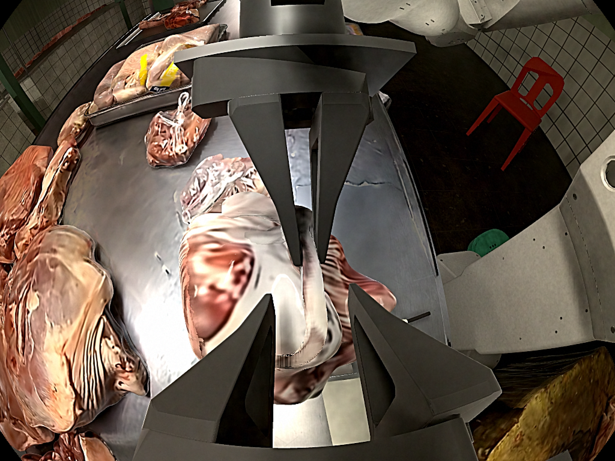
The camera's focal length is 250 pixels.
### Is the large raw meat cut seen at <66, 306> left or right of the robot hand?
left

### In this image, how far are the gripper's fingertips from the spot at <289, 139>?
40.3 cm

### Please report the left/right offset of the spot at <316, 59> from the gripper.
right by 0.4 cm

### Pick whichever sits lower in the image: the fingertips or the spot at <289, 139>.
the fingertips

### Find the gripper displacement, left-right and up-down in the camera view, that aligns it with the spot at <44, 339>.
left by 32.6 cm; down by 11.5 cm

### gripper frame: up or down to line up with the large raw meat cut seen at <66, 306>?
down

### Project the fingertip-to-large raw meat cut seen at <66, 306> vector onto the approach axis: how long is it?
5.7 cm

